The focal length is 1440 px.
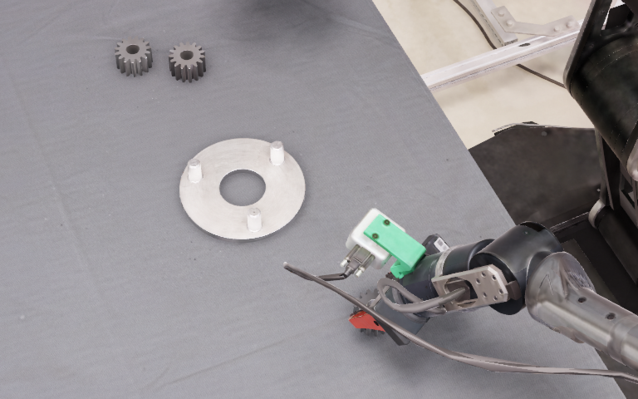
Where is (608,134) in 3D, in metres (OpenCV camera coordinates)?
(0.372, -0.084, 1.848)

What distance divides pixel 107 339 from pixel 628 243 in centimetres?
98.8

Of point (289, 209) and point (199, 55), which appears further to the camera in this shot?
point (199, 55)

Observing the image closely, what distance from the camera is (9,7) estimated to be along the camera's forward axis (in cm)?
173.3

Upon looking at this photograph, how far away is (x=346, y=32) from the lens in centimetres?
171.7

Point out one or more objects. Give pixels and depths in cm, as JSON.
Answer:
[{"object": "silver carrier", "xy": [212, 174], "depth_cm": 157.8}]

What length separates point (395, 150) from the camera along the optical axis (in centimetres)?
161.3

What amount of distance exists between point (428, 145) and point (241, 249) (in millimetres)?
250

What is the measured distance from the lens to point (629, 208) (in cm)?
213.3

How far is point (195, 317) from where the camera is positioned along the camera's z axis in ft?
4.85

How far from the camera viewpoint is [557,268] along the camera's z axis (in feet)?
3.94

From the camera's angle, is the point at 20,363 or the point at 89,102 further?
the point at 89,102

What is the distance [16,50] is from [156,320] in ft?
1.36

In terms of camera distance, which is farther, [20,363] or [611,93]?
[611,93]

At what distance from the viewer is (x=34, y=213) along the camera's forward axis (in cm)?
155.4

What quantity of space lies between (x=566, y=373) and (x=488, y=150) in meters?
1.21

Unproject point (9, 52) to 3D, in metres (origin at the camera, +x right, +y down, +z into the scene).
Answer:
(-0.363, -0.172, 1.690)

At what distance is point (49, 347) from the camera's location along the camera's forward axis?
145.5 centimetres
